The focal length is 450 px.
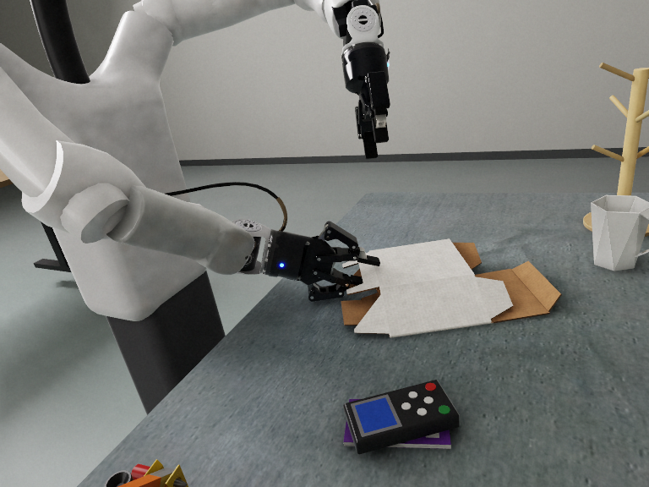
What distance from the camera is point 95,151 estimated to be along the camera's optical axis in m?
0.486

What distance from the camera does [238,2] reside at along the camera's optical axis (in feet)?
2.842

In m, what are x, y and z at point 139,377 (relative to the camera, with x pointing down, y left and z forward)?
(0.265, 0.365, 0.888)

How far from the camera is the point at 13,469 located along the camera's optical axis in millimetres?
1695

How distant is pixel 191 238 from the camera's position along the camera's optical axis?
550 millimetres

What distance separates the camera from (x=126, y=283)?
74.9cm

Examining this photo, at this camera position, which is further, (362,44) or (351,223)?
(351,223)

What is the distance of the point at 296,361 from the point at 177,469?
0.792ft

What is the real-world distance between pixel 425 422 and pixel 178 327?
1.774 ft

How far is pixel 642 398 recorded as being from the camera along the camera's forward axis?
485 millimetres

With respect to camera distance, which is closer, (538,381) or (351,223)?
(538,381)

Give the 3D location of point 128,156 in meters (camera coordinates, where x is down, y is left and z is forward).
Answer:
(-0.139, 0.315, 0.719)

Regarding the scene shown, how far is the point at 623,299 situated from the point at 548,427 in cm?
28.3

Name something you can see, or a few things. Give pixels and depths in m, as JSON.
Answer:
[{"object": "manual", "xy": [439, 443], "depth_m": 0.463}, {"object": "white cup", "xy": [622, 238], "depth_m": 0.680}, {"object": "controller", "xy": [390, 413], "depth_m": 0.483}, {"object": "box", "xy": [436, 270], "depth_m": 0.710}, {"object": "wooden storage rack", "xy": [640, 79], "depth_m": 0.729}]

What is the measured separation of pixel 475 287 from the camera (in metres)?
0.670

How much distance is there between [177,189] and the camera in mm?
818

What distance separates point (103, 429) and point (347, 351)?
1624 millimetres

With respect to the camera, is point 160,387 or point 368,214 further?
point 368,214
